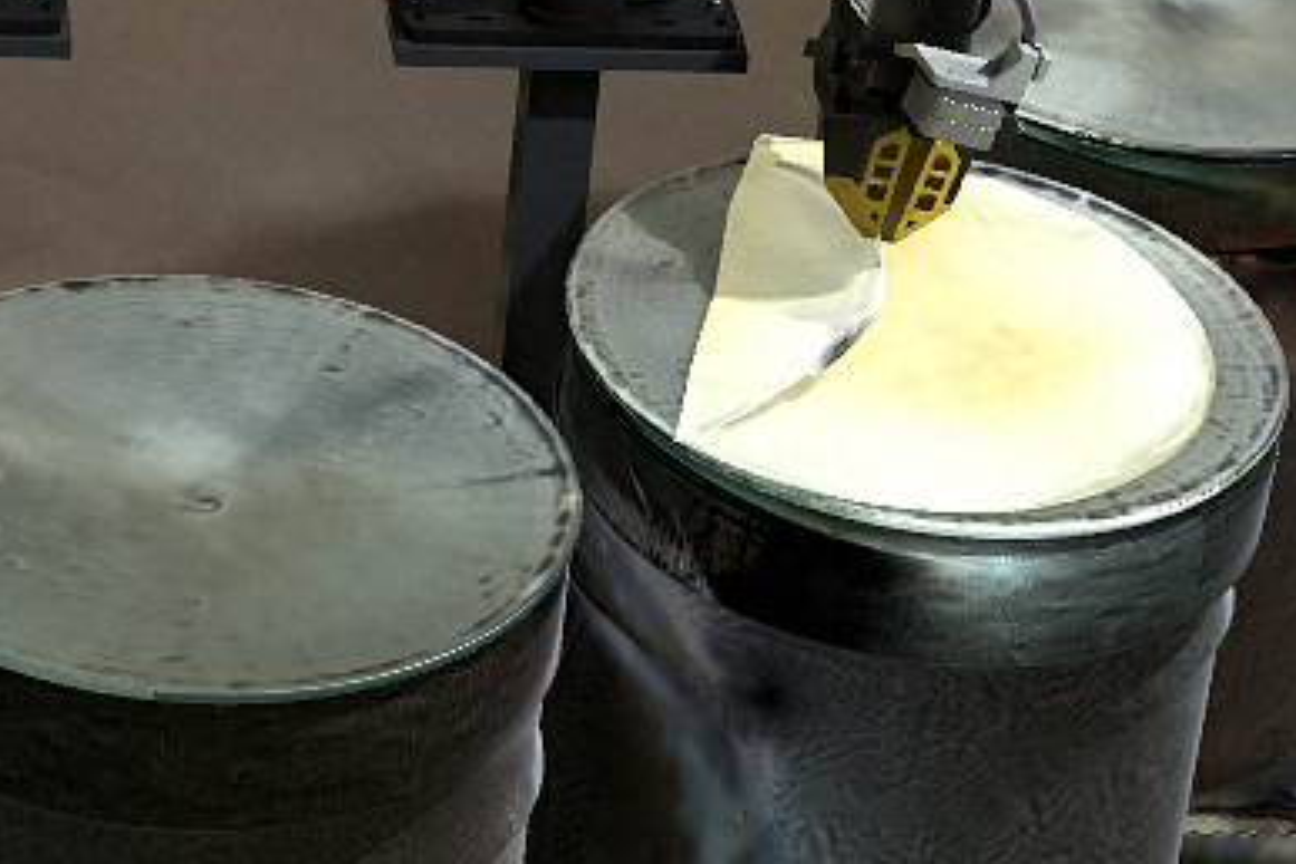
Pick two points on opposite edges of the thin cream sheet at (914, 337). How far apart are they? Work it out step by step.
Real size: about 26.8 cm
Endpoints: (716, 293), (1212, 403)
Size in the image = sqrt((1212 - 716)^2 + (403 - 293)^2) = 508 px
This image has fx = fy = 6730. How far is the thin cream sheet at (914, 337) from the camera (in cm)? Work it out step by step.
Depth = focal length * real size / size in the image = 6730 * 26.8 / 508 = 355.0 cm
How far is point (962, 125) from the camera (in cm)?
349.6
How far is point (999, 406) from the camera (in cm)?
351.3
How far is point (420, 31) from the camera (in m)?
3.947
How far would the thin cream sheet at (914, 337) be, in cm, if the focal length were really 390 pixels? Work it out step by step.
Depth = focal length * real size / size in the image = 390 * 26.8 / 508 = 20.6 cm
